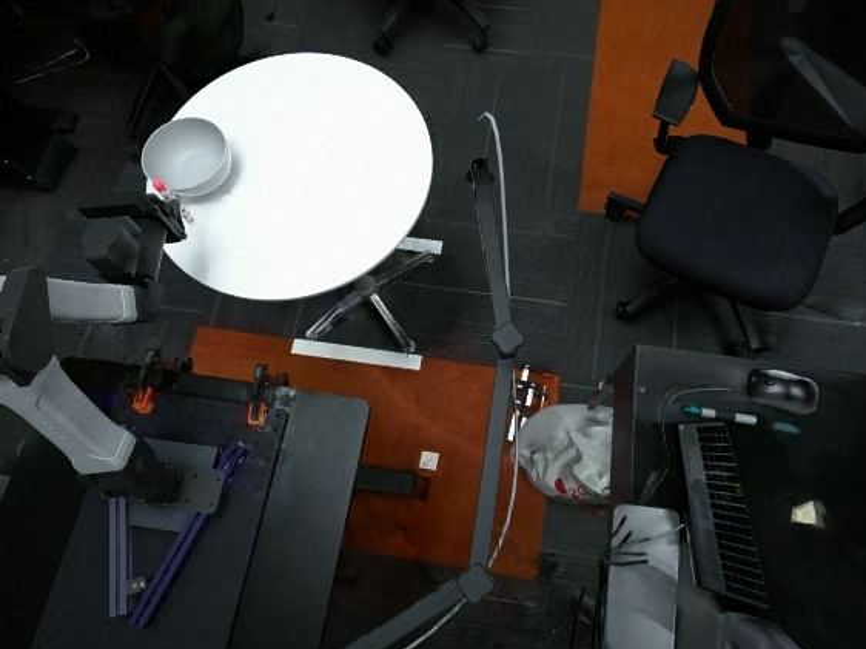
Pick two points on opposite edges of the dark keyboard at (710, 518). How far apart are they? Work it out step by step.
Physical size ≈ 10.0 cm
Edges: (685, 525), (747, 510)
Apparent size = sqrt((747 - 685)^2 + (525 - 510)^2) = 64 px
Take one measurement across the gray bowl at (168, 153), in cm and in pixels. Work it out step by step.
Physical size ≈ 18.0 cm
Edges: (141, 156), (230, 156)
Apparent size = 230 - 141 = 89 px
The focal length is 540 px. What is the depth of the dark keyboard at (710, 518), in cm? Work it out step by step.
Distance = focal length * physical size / apparent size = 540 * 10.0 / 64 = 84.4 cm
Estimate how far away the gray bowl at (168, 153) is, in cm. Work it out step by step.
Distance = focal length * physical size / apparent size = 540 * 18.0 / 89 = 109.2 cm
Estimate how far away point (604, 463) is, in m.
1.482
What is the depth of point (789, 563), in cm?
88.1
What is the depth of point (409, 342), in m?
1.764
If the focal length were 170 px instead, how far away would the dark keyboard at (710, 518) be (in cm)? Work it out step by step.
Distance = focal length * physical size / apparent size = 170 * 10.0 / 64 = 26.6 cm
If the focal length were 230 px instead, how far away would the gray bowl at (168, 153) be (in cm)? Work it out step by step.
Distance = focal length * physical size / apparent size = 230 * 18.0 / 89 = 46.5 cm
